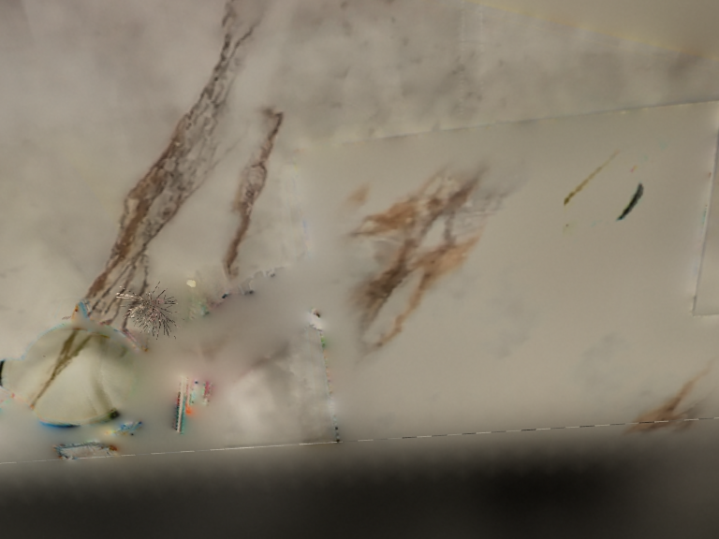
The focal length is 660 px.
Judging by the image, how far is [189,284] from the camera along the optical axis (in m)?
0.48

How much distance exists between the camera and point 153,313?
498 mm

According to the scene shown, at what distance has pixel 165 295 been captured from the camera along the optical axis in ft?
1.60

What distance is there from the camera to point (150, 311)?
1.588 feet

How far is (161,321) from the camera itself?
500mm

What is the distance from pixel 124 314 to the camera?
48.1cm

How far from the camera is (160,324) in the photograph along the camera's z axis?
0.50m

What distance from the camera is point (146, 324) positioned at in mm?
499
